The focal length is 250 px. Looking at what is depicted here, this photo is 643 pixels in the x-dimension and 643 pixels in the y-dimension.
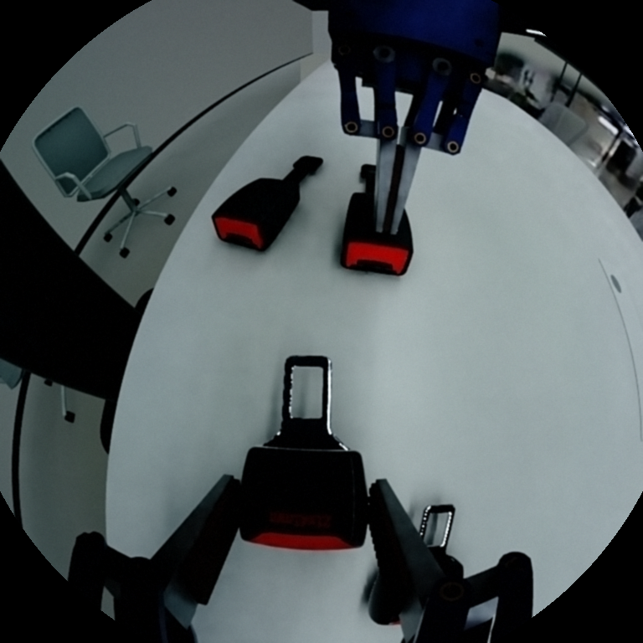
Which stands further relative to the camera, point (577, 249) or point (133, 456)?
point (577, 249)

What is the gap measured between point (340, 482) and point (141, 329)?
18.4cm

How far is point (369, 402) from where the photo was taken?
0.478ft

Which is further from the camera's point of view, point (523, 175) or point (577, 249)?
point (523, 175)

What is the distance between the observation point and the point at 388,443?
135 millimetres

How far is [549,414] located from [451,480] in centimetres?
10.6

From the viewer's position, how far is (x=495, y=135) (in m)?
0.377

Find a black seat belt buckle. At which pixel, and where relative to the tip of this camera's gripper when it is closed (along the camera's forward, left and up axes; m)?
[265, 204], offset (0.086, 0.036, 0.165)

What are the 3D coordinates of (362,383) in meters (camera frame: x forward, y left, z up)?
(0.151, -0.026, -0.038)

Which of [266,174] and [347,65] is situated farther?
[266,174]

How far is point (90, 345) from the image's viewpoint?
196 mm

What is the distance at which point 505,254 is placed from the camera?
201 millimetres

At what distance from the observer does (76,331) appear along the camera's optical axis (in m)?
0.174

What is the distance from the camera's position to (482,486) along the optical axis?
117 millimetres

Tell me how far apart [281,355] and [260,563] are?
0.141 m

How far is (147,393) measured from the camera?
0.145 meters

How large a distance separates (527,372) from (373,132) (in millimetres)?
201

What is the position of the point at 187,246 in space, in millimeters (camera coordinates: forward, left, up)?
(202, 124, 69)
